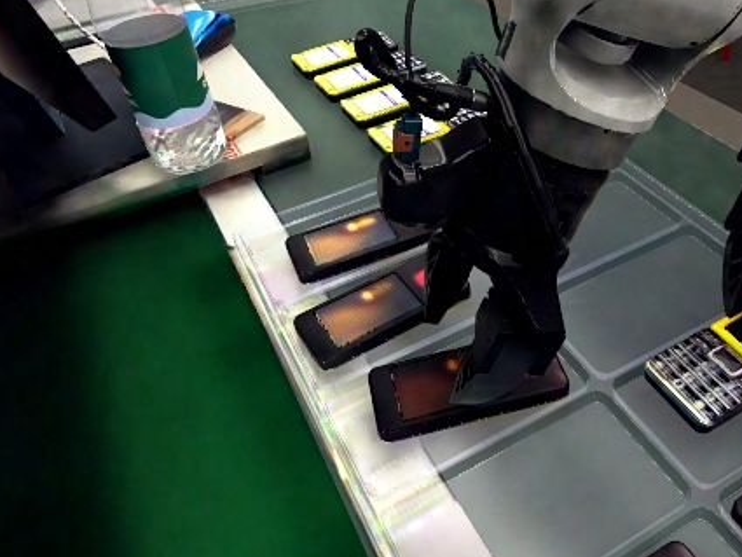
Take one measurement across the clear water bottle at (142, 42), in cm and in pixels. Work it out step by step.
Actual span: about 6.6 cm
Opposite edges: (110, 57), (186, 24)
Span in pixels = sqrt((186 - 110)^2 + (57 - 24)^2) = 83 px
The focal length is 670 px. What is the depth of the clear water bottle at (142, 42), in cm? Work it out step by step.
Depth = focal length * actual span / span in pixels = 670 * 6.6 / 83 = 53.3 cm
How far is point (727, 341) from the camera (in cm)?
42.4
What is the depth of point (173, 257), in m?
0.592
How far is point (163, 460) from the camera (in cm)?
43.7
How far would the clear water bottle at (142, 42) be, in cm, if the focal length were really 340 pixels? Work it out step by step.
Depth = focal length * actual span / span in pixels = 340 * 6.6 / 83 = 27.0 cm
